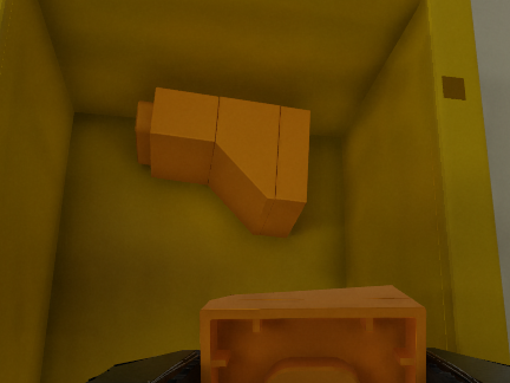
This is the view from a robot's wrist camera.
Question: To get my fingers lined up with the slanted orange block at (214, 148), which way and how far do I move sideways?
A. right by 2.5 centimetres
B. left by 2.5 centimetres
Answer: B

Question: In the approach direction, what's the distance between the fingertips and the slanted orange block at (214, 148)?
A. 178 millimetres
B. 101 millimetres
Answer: B

